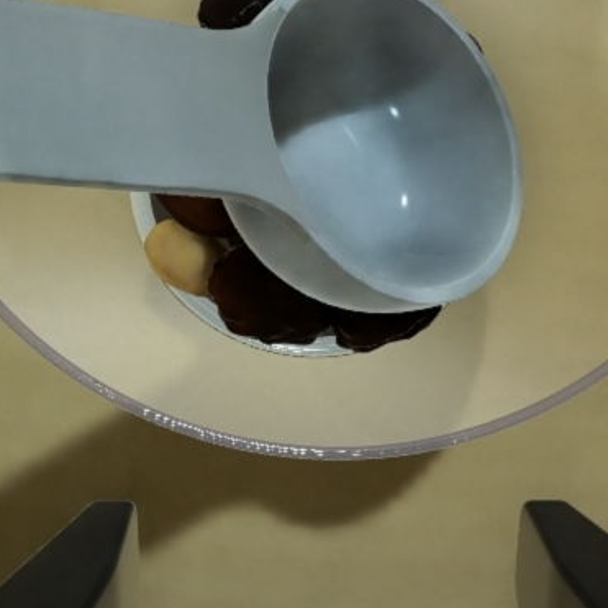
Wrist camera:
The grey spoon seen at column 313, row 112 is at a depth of seventeen centimetres.
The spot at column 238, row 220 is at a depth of fifteen centimetres.
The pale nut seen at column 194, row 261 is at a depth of eighteen centimetres.
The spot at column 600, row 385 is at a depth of eighteen centimetres.
